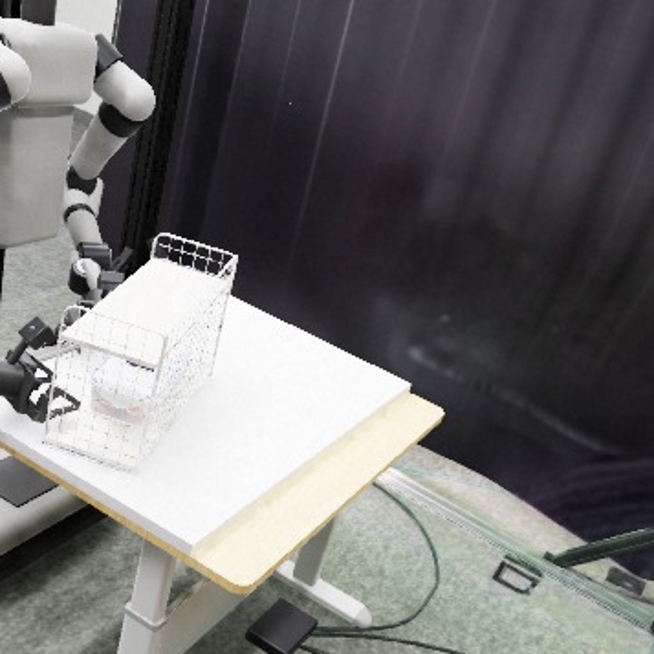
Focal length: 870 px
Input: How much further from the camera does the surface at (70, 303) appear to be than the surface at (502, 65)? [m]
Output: 0.71
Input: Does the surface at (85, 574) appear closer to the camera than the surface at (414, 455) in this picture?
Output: Yes.
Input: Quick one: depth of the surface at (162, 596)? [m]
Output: 1.32
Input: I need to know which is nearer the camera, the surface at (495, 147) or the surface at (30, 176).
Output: surface at (30, 176)
